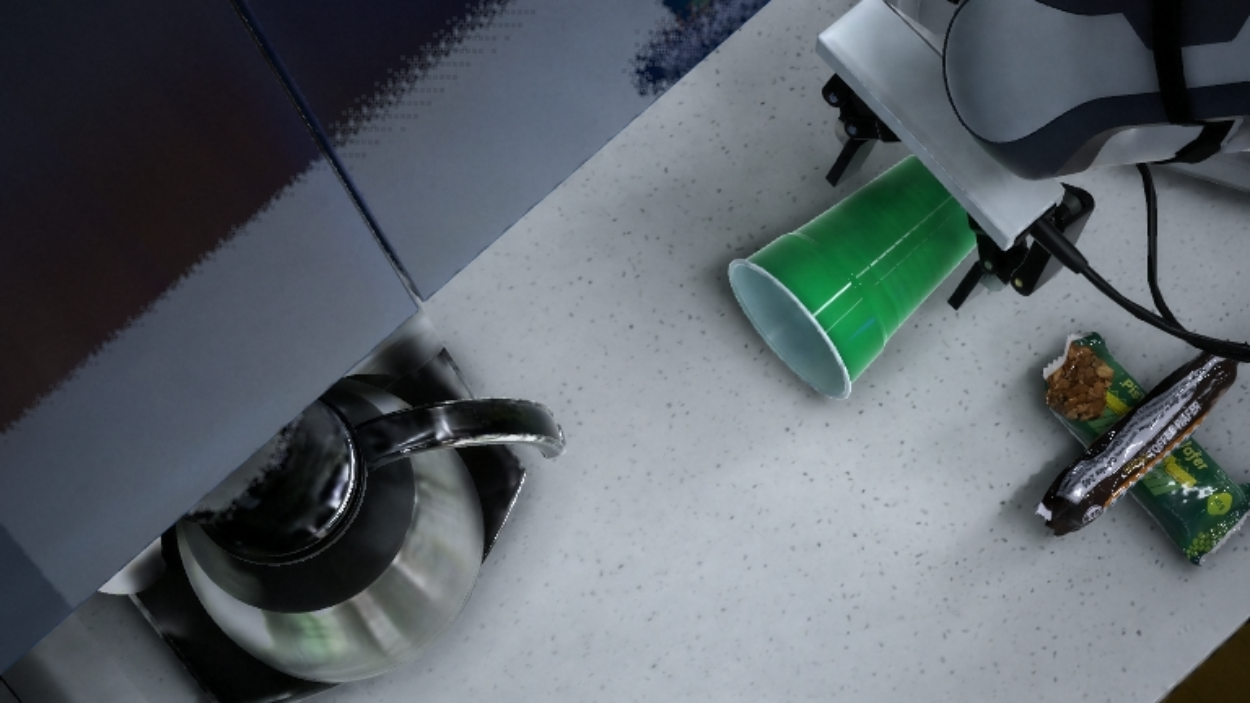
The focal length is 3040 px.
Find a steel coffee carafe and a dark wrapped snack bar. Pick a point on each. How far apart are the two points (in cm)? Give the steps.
Steel coffee carafe: pixel (430, 562), depth ≈ 150.5 cm
Dark wrapped snack bar: pixel (1153, 440), depth ≈ 155.6 cm
Gap across the image ≈ 37.1 cm
Depth gap = 155.6 - 150.5 = 5.1 cm
Total distance = √(gap across the image² + depth gap²) = √(37.1² + 5.1²) = 37.4 cm
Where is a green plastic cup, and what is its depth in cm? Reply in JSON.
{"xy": [848, 300], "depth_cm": 154.9}
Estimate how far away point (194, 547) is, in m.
1.47
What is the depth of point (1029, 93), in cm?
126.6
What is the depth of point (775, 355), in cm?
162.8
